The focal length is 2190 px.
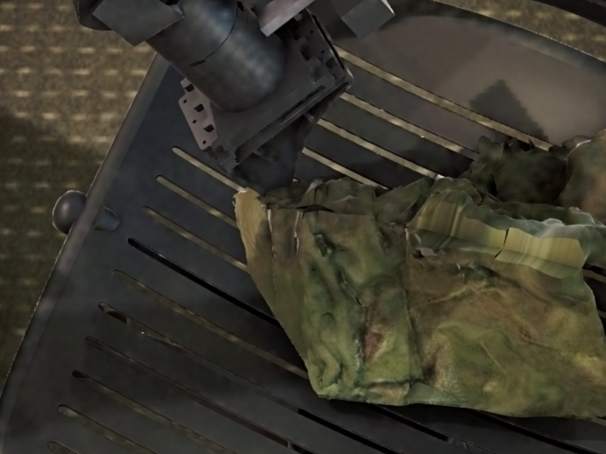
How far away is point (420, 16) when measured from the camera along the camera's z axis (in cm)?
152.2

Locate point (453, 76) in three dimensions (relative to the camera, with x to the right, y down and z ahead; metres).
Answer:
(0.104, -0.104, 1.516)

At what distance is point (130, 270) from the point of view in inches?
56.48

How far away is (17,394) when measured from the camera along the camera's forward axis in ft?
4.534

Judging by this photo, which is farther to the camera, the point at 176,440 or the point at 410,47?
the point at 410,47

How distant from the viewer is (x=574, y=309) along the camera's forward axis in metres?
1.300

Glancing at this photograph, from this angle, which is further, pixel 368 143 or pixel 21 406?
pixel 368 143

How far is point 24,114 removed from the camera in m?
2.045

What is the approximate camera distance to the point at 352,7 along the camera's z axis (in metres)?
1.282

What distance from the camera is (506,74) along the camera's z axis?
150.8 centimetres

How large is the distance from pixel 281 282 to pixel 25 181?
664 mm

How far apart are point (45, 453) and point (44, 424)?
1.9 centimetres

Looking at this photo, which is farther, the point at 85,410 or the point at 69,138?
the point at 69,138

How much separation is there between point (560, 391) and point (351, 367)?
0.438 feet

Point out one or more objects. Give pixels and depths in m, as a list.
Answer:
- camouflage cloth (503, 325): 1.334 m

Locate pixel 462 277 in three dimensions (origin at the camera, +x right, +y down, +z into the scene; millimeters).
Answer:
(97, 31, 1334)

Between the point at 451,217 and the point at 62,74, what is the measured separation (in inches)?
31.98

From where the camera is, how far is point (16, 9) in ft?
6.896
